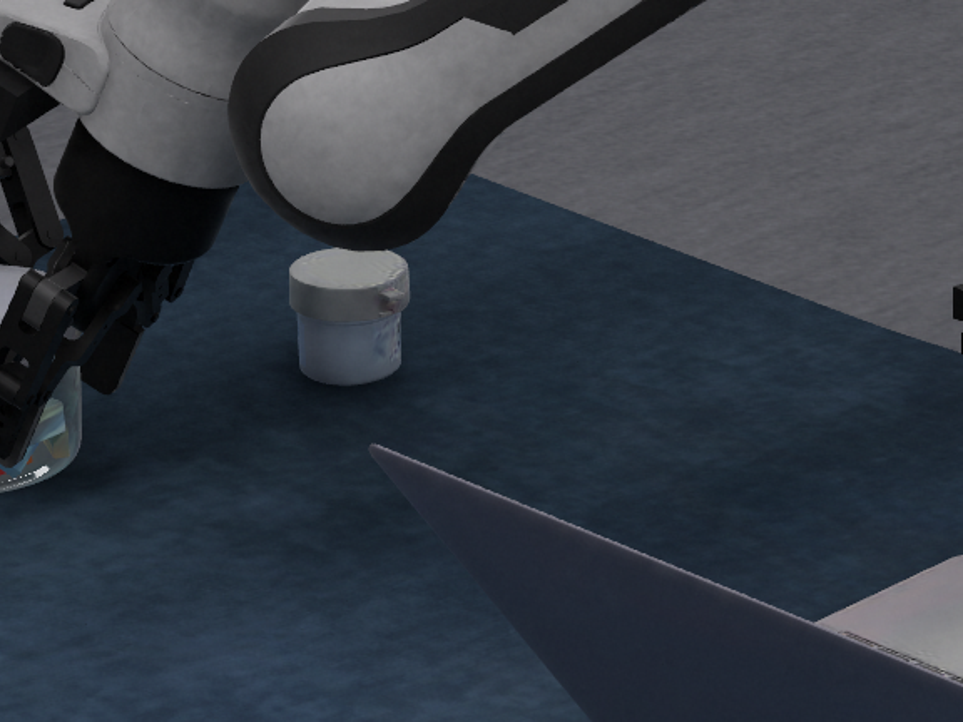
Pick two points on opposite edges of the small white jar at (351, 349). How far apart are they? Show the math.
Physical span ≈ 4.7 cm
Edge pixels: (299, 349), (400, 349)
Span in pixels = 400 − 299 = 101 px
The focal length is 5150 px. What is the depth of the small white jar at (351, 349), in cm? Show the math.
Depth = focal length × physical span / span in pixels = 5150 × 4.7 / 101 = 239.7 cm
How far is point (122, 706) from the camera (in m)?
2.082
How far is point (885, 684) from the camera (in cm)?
172.8
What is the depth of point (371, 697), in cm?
208.0
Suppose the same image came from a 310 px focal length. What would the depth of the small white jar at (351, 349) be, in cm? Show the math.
Depth = focal length × physical span / span in pixels = 310 × 4.7 / 101 = 14.4 cm
